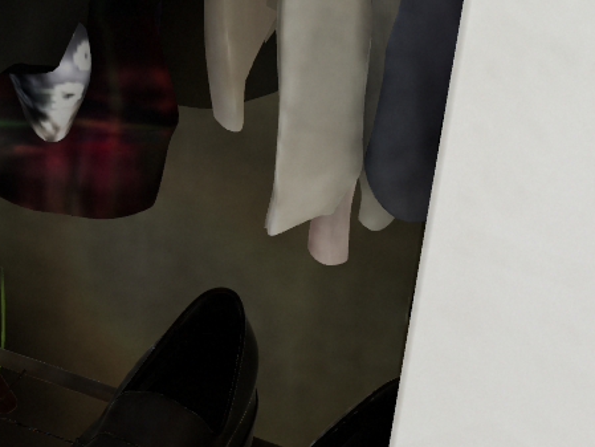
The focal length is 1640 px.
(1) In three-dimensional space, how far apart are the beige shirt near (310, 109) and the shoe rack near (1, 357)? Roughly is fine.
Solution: Approx. 21 in.
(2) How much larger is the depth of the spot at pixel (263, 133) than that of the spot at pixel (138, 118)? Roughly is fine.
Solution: Approx. 20 in.
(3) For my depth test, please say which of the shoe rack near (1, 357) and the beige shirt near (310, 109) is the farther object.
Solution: The shoe rack.
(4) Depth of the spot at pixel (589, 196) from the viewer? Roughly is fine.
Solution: Approx. 15 in.
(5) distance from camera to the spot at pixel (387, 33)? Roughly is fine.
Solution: Approx. 27 in.
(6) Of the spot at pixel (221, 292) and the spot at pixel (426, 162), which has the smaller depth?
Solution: The spot at pixel (426, 162).
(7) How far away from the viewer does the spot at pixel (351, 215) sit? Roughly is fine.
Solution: Approx. 51 in.
